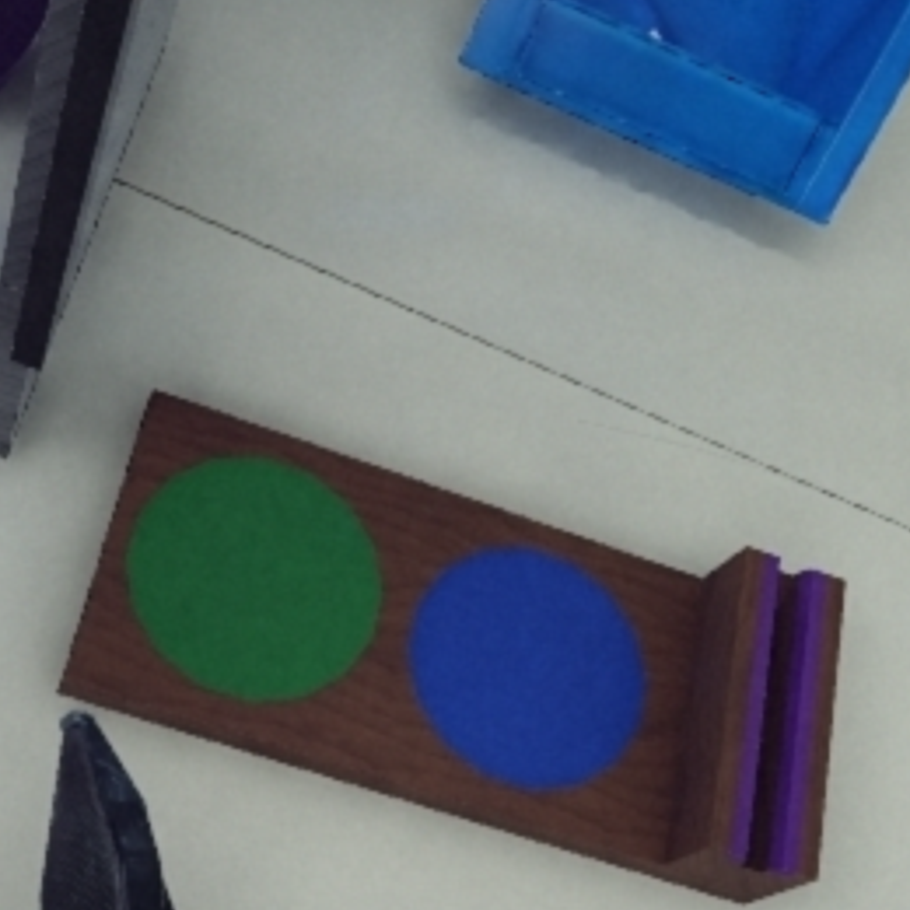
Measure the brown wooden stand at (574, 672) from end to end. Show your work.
True size ≈ 19.1 cm
Edge pixels: (109, 530), (829, 751)
Size in pixels = sqrt((829 - 109)^2 + (751 - 530)^2) = 753 px
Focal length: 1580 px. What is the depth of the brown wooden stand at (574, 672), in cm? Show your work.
Distance from the camera = focal length * true size / size in pixels = 1580 * 19.1 / 753 = 40.1 cm
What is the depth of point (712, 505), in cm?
46.5
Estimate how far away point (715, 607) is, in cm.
42.5
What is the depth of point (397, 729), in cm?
39.9
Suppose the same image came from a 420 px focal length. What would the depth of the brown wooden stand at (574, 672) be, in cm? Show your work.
Distance from the camera = focal length * true size / size in pixels = 420 * 19.1 / 753 = 10.7 cm
